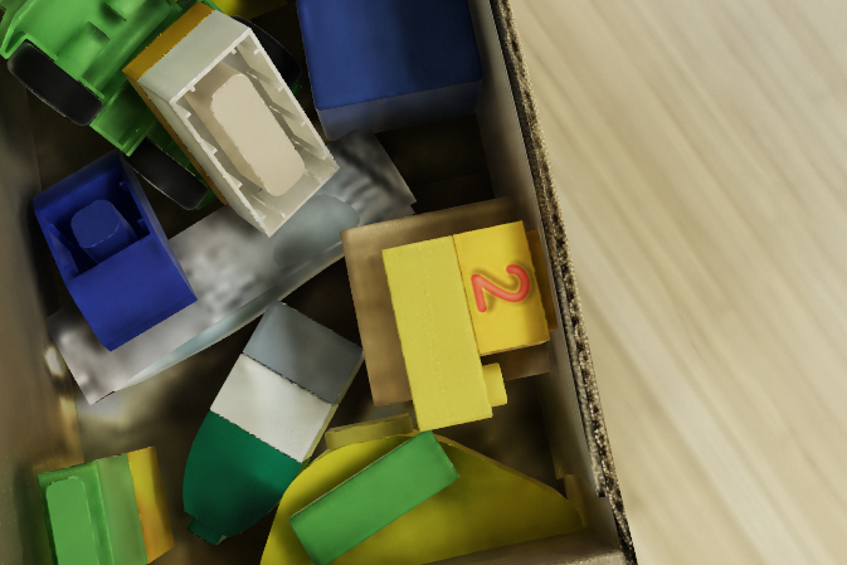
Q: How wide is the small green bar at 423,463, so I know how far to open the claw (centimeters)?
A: 1.6 cm
